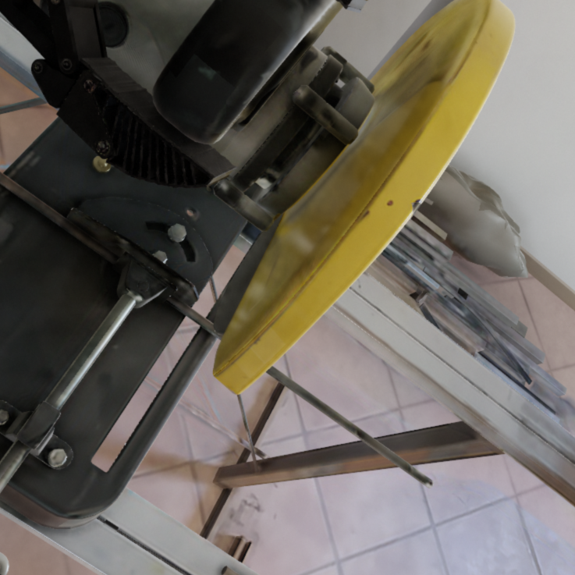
Q1. How far is the long metal rod located at [62, 220] located from the spot at pixel [79, 442] in millimetres? Number only.
A1. 183

Q2. How far does the long metal rod located at [62, 220] lie from the point of view of this shot in millimetres? Number only.
A2. 579

Q3. Please tell me the depth of the spot at pixel [79, 442] as seen from the camera. Measure in millimetres. Number only.
A3. 543

Q4. In this image, is the spot at pixel [27, 567] over 3000 mm away from the camera? Return a boolean.
A4. false

Q5. Distance of the spot at pixel [147, 7] from camera < 800 mm? Return a boolean.
A5. true

